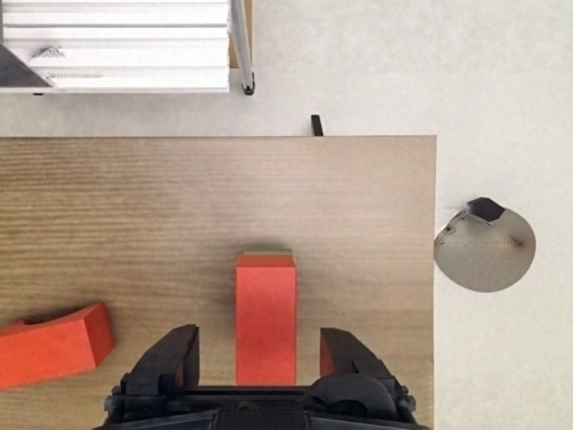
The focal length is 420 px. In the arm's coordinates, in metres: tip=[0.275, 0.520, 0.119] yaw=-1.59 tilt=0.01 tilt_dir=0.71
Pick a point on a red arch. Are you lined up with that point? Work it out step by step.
Red arch: at (61, 346)
Spot straight below the gripper: (261, 326)
Offset right in the image ~ -0.113 m
Offset up in the image ~ -0.022 m
Image right, in the arm's axes = (cos(yaw), sin(yaw)) = (cos(-1.59), sin(-1.59)) = (-0.019, -1.000)
Image up, in the arm's axes = (-sin(yaw), cos(yaw)) = (1.000, -0.019)
Move = offset right * image right + offset up * image up = -0.113 * (-0.019, -1.000) + (-0.022) * (1.000, -0.019) = (-0.020, 0.113) m
New position = tip + move = (0.275, 0.520) + (-0.020, 0.113) = (0.255, 0.633) m
Length of the move = sqrt((-0.020)**2 + 0.113**2) = 0.115 m
Lined up (within 0.02 m)? 0.115 >= 0.02, so no
